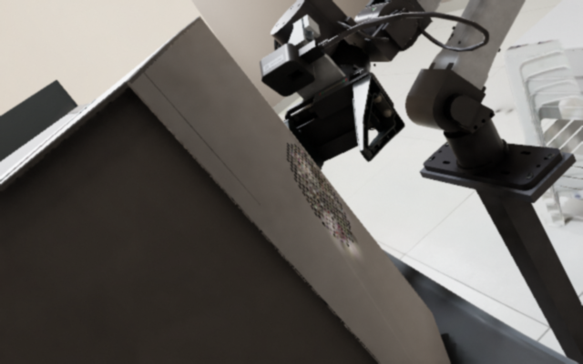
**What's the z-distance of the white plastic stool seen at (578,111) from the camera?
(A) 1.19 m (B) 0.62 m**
(A)

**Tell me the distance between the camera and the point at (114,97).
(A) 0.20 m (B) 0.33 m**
(A)

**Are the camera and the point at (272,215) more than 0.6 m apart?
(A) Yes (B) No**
(B)

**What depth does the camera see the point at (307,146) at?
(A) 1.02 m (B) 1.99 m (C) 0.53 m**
(C)

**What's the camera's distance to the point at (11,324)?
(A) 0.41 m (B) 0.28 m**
(B)

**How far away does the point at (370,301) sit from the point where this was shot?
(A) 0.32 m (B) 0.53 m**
(A)

